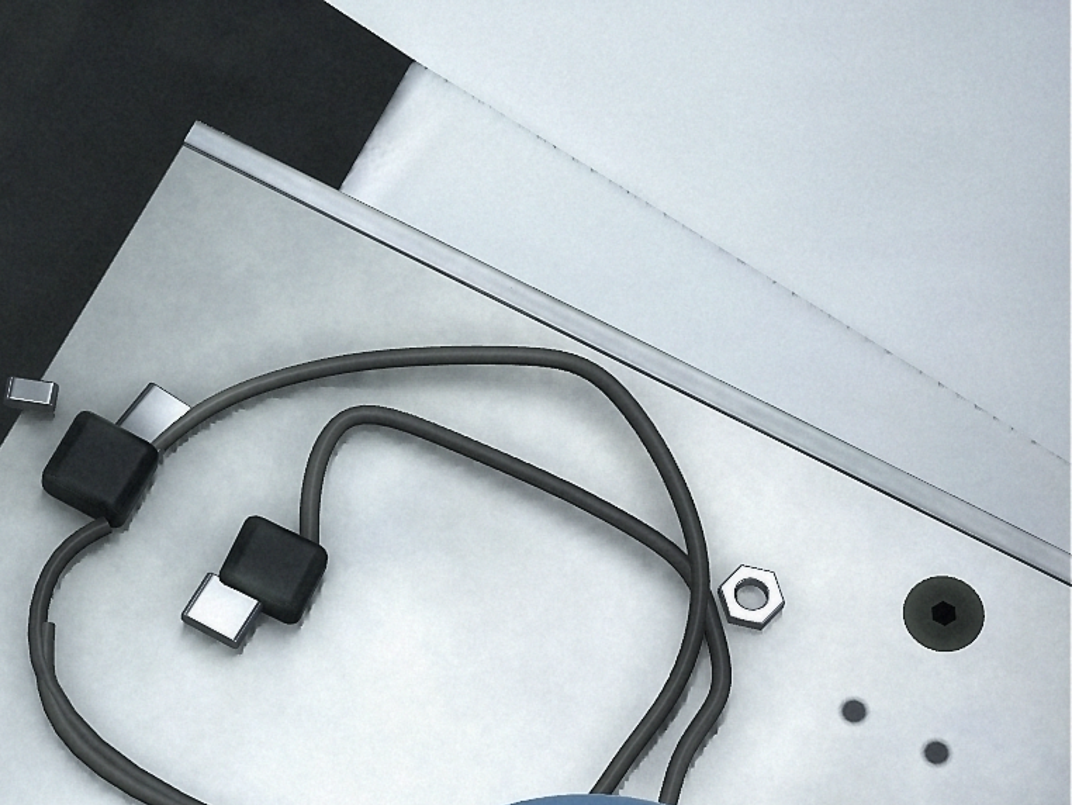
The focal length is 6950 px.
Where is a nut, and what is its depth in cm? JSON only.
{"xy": [763, 614], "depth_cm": 148.5}
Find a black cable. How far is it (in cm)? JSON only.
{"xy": [103, 482], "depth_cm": 148.8}
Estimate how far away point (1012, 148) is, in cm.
174.8
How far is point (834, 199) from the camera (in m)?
1.74
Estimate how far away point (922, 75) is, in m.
1.75
